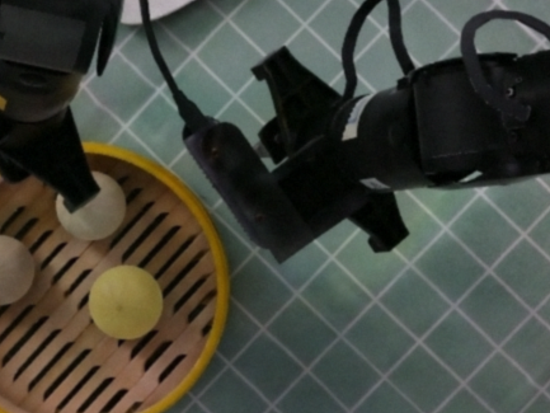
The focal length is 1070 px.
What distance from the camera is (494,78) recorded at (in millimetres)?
510

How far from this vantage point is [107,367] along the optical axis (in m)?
0.814

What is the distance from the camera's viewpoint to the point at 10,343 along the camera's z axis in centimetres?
81.4

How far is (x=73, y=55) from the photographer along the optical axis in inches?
19.66

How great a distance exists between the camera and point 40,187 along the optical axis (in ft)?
2.676

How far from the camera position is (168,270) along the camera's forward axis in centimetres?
81.6

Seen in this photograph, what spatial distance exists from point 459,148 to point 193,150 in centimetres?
15.7

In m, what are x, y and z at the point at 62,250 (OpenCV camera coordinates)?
(-0.163, 0.034, 0.815)

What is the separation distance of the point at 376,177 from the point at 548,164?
108 mm

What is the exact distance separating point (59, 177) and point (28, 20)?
173 mm

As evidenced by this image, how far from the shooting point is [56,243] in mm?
815

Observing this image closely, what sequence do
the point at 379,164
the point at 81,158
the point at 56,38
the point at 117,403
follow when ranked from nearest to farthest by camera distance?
the point at 56,38, the point at 379,164, the point at 81,158, the point at 117,403

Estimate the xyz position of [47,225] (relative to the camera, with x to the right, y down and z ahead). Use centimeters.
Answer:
(-17.4, 1.5, 81.5)

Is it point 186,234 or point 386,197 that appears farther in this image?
point 186,234

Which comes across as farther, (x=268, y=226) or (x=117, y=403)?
(x=117, y=403)

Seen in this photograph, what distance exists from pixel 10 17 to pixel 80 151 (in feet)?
0.566

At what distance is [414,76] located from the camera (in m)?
0.532

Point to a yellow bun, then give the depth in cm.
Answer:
(118, 290), 77.7 cm
